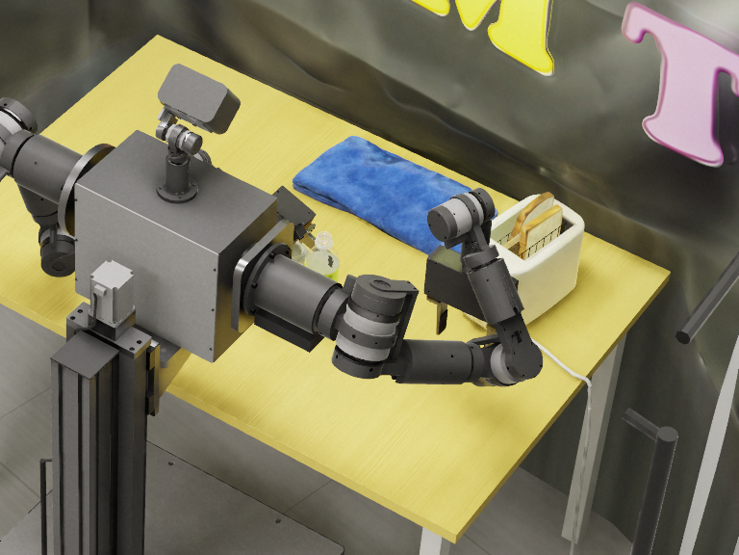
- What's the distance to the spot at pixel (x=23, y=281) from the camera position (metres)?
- 4.6 metres
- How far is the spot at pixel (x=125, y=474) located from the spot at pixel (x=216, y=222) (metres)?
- 0.5 metres
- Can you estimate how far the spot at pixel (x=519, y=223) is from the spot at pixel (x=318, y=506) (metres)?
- 1.0 metres
